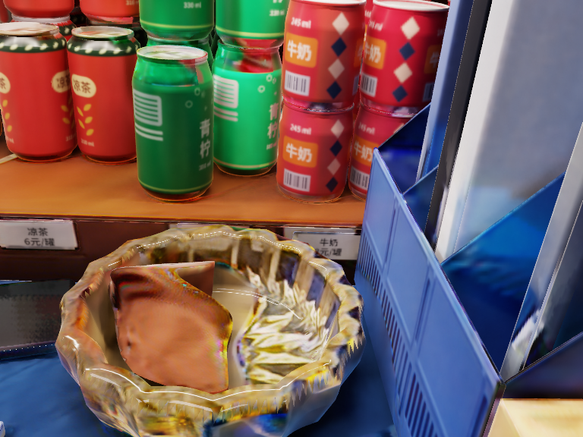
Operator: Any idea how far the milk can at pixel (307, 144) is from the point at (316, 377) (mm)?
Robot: 224 mm
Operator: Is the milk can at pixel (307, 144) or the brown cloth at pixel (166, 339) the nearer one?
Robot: the brown cloth
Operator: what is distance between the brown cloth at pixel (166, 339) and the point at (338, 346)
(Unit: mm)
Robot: 112 mm
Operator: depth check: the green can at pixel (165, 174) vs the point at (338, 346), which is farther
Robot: the green can at pixel (165, 174)
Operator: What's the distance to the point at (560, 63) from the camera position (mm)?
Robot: 235 mm
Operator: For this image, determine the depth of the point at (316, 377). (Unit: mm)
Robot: 297 mm
